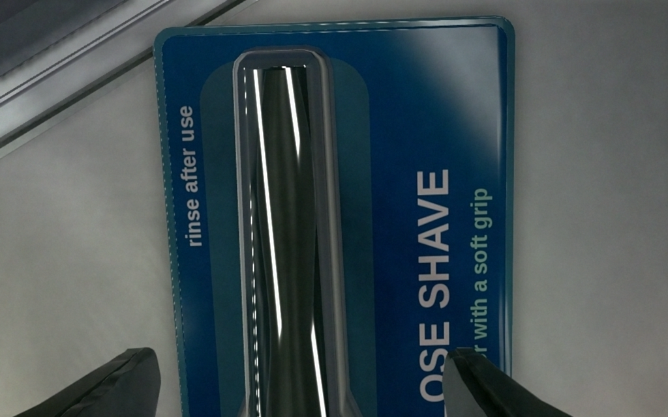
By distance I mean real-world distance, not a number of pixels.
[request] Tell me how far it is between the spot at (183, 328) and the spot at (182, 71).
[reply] Approx. 7.9 centimeters.
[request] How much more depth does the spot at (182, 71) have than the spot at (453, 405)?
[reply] Approx. 5.4 centimeters.
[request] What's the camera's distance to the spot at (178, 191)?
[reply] Approx. 19.7 centimeters.
